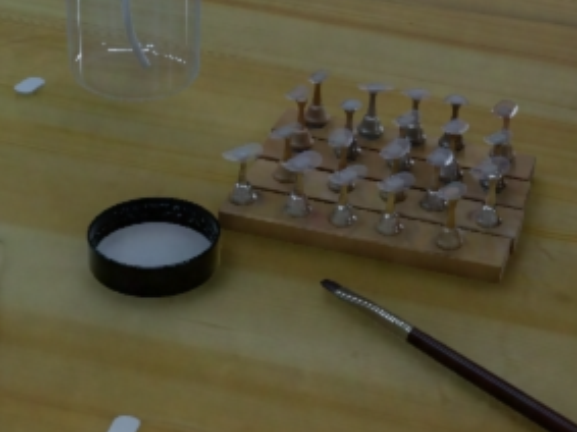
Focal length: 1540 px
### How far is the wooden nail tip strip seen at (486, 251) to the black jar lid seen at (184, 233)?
4.5 inches

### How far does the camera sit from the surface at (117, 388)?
20.4 inches

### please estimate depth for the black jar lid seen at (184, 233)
23.4 inches

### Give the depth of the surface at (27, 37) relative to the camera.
29.1 inches

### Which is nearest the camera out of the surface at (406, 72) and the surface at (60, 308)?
the surface at (60, 308)

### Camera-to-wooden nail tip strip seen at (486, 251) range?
22.9 inches

